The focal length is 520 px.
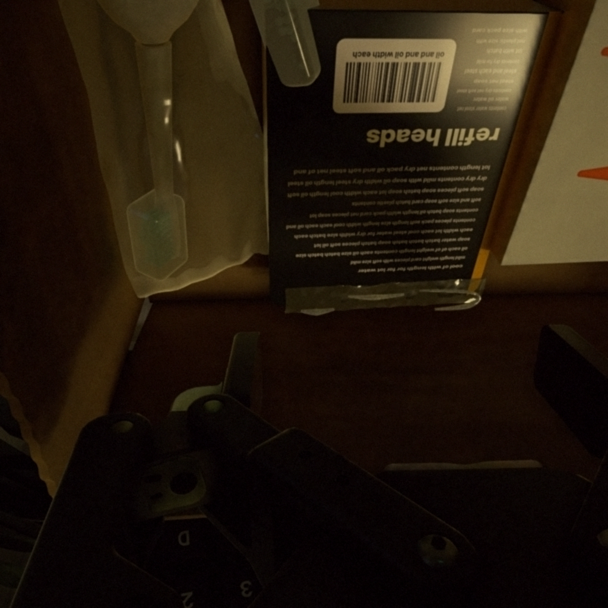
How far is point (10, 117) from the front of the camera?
10.4cm

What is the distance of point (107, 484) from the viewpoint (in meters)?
0.090

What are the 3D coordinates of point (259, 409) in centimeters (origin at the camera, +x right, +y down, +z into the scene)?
(-1.3, 3.0, 14.7)

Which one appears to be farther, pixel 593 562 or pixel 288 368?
pixel 288 368

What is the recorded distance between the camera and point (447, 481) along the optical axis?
0.094 meters

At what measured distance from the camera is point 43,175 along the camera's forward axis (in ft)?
0.390

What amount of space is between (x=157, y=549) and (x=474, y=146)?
173 mm

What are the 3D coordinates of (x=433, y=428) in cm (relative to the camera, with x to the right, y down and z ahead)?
(4.5, 4.3, 17.8)

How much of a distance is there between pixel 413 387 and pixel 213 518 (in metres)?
0.100

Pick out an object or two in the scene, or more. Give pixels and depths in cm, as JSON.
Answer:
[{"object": "small black carton", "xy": [412, 209], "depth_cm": 17.7}]

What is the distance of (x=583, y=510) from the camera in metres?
0.079

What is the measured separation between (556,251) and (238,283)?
0.398 feet

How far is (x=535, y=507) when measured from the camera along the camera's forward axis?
0.287 ft

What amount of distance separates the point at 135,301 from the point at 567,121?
0.525 feet

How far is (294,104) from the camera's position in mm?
150

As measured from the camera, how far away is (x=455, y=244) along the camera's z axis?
0.189 metres

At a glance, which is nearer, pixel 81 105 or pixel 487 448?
pixel 81 105

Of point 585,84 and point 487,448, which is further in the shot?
point 487,448
